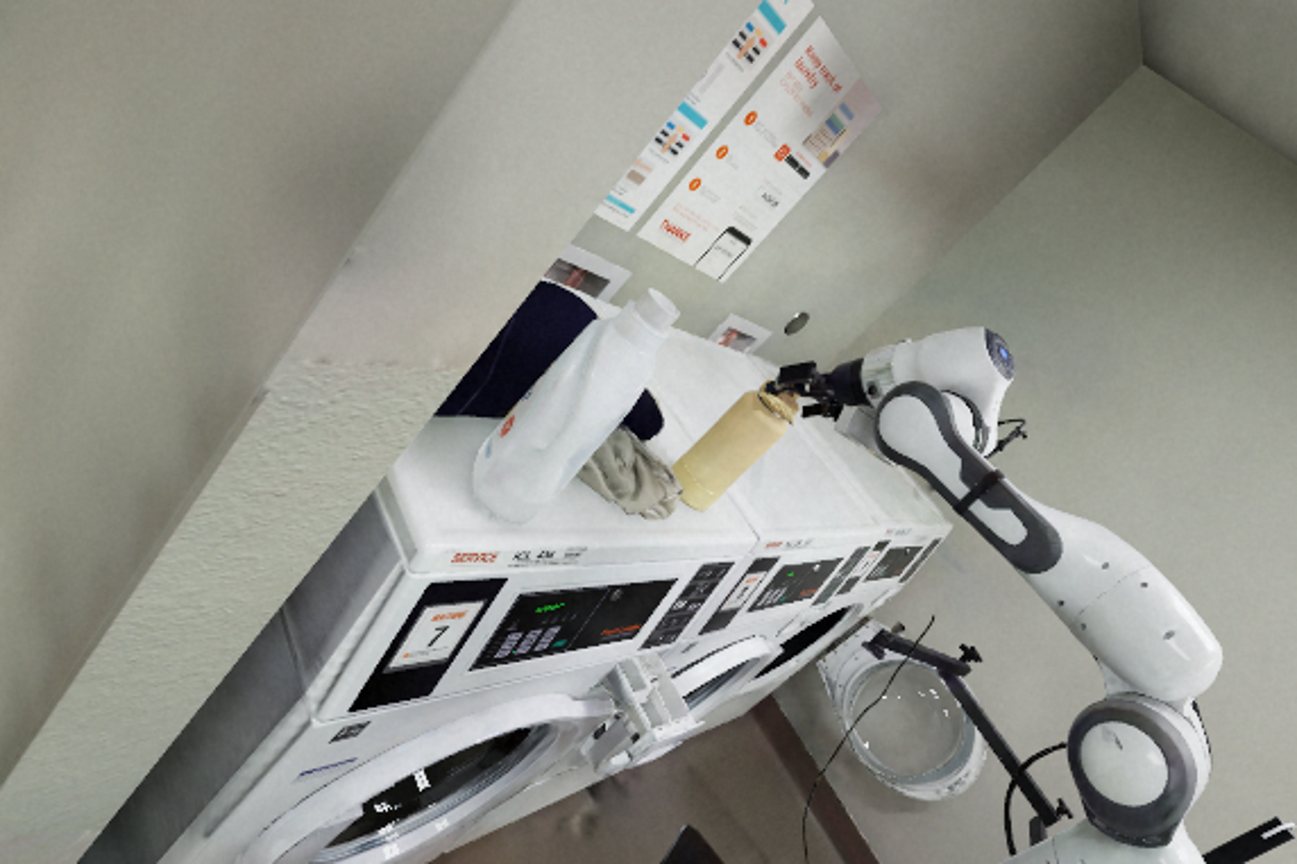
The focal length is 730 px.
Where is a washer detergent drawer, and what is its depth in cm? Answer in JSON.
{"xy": [663, 706], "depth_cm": 124.6}
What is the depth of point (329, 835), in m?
0.956
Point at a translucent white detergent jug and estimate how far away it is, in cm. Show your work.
Position in the image: (617, 370)
Opposite edges: (485, 508), (646, 324)
Size in pixels = √((646 − 485)² + (508 − 324)²) = 244 px
True size ≈ 27.4 cm
Depth = focal length × true size / size in pixels = 730 × 27.4 / 244 = 82.0 cm
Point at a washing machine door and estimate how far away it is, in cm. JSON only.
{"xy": [434, 776], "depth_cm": 131.6}
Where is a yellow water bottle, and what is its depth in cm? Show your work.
Position in the image: (733, 427)
Opposite edges: (705, 431), (745, 471)
Size in pixels = √((745 − 705)² + (471 − 431)²) = 57 px
True size ≈ 9.0 cm
Depth = focal length × true size / size in pixels = 730 × 9.0 / 57 = 115.3 cm
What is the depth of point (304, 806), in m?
0.926
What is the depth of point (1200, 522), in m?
2.199
